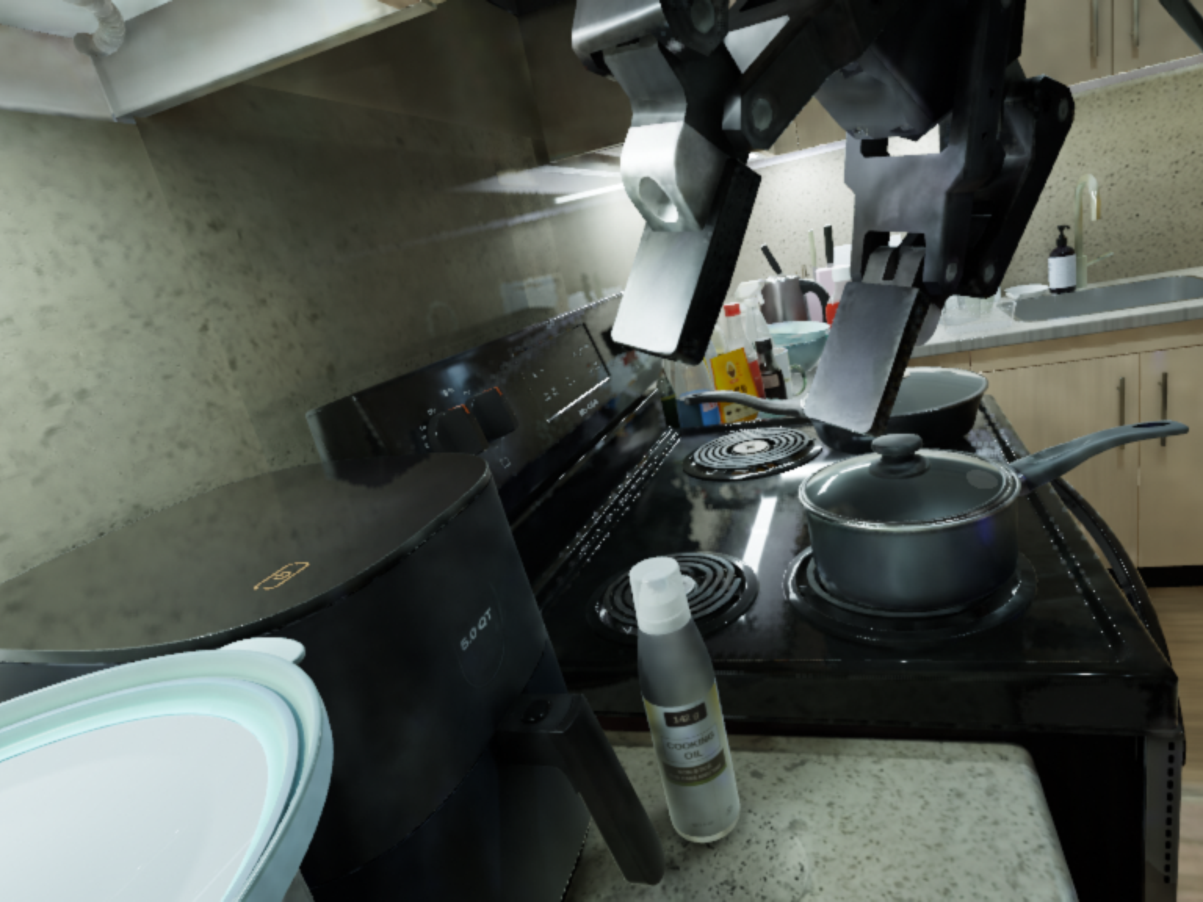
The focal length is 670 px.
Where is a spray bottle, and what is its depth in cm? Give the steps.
Position in the image: (700, 775)
Edges: (651, 738), (723, 723)
Size in the image = √((723 − 651)² + (738 − 723)²) = 74 px
Real size ≈ 5.1 cm
Distance from the camera = focal length × real size / size in the image = 670 × 5.1 / 74 = 46.2 cm
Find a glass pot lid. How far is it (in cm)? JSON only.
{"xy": [867, 492], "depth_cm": 60.4}
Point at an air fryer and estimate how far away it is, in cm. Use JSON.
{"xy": [512, 824], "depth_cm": 40.4}
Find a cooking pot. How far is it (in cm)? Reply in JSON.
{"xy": [917, 578], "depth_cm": 57.0}
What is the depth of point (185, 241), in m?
0.554
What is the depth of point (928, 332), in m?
0.175
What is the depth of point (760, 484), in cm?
98.1
